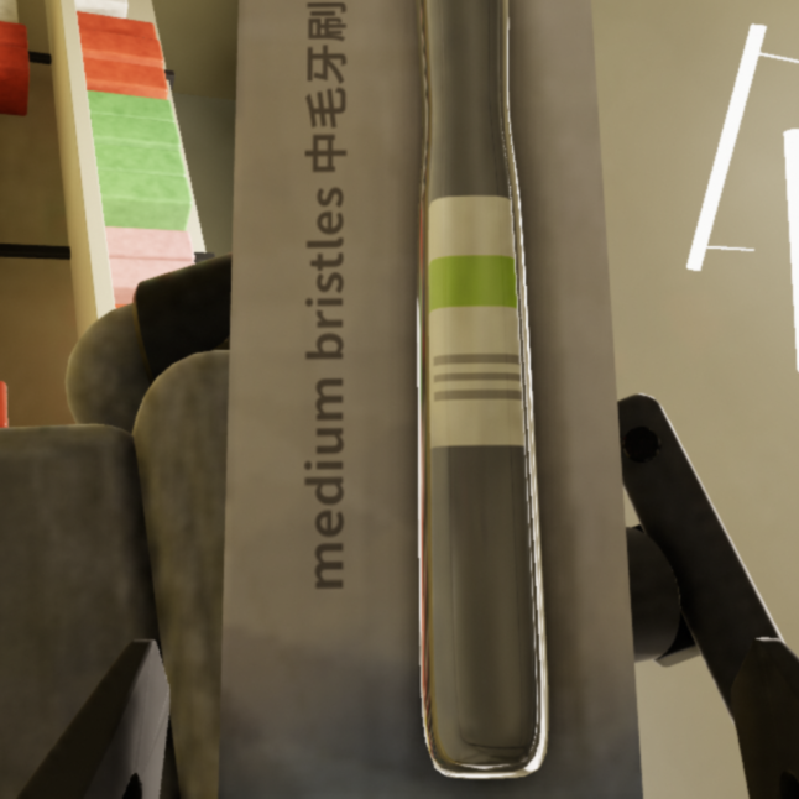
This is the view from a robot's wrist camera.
Input: Side offset from my fingertips to the point at column 303, row 207, in millimeters?
Output: 21 millimetres left.
Input: How far should I advance the hand so its fingertips are level with the point at column 303, row 207, in millimeters?
Output: 50 millimetres.
